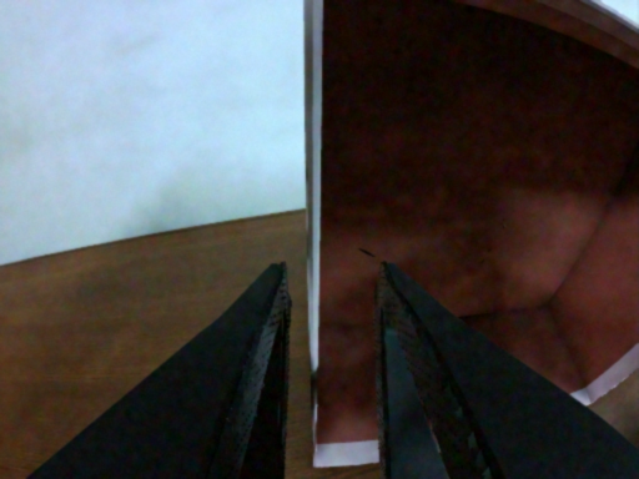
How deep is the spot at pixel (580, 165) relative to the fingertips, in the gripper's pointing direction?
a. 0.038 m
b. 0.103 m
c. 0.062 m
c
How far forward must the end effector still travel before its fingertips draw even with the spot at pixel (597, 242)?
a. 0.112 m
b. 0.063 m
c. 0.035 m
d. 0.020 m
b
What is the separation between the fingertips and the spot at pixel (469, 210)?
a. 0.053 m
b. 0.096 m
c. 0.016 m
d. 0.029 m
b
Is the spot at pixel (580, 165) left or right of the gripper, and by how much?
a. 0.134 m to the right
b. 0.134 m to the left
a
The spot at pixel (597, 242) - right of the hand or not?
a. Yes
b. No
a
